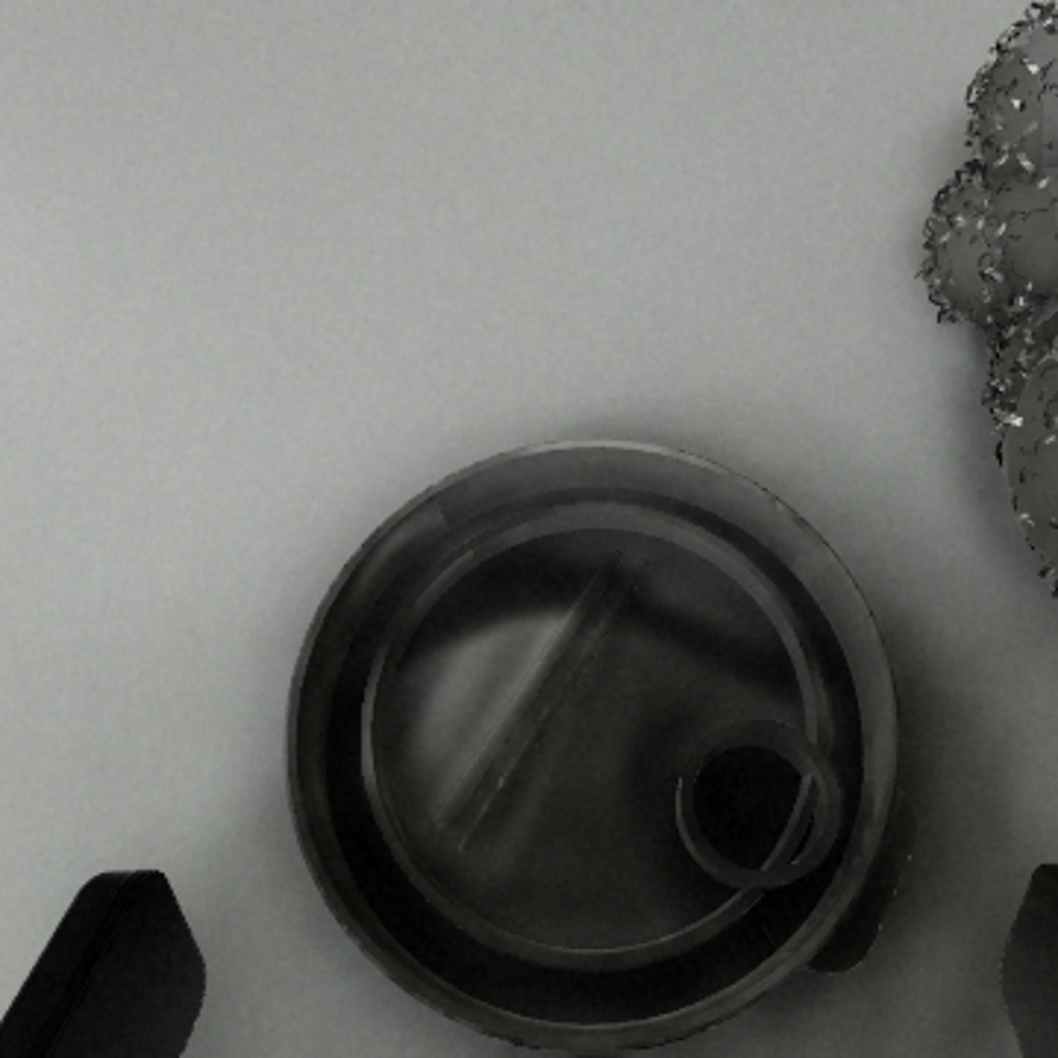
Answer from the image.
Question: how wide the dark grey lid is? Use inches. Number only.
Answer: 3.2

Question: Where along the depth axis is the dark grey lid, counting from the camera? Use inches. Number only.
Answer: 4.9

